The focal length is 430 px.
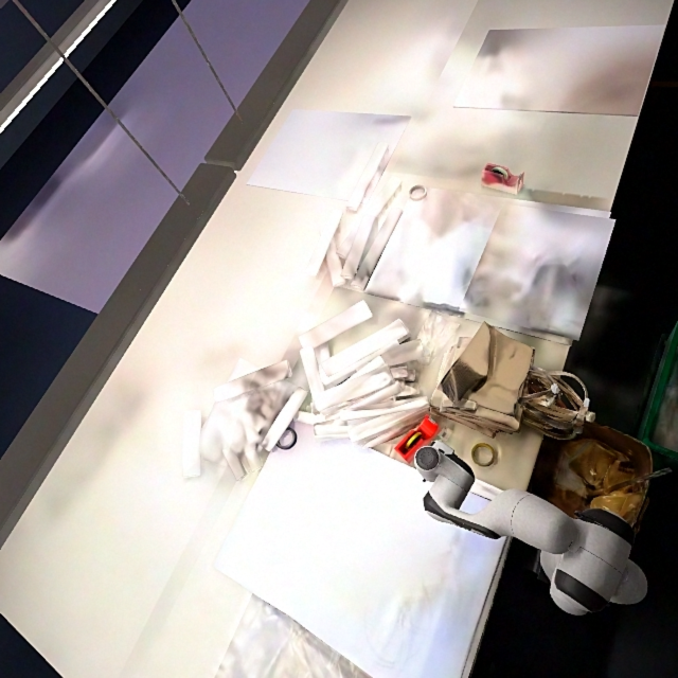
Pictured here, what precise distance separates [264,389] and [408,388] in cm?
69.6

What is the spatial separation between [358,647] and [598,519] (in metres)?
1.087

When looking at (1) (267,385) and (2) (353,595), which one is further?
(1) (267,385)

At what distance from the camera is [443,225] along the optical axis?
7.418ft

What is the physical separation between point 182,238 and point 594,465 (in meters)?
1.888

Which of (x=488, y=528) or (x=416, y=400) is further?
(x=416, y=400)

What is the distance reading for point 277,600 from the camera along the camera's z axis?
5.661 ft

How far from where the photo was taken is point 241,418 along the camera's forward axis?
6.609ft

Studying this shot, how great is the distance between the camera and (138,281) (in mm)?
900

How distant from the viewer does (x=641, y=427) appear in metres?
2.134

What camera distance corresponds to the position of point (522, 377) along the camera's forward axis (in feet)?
5.402

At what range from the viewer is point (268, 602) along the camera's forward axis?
1.731m

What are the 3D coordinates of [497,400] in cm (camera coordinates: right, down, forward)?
(60.0, 23.5, 163.1)

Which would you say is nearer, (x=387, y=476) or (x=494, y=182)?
(x=387, y=476)

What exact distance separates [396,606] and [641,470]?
1124mm

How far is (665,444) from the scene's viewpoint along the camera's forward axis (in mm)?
1887

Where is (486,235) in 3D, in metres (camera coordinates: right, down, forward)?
(0.741, -0.518, 2.157)
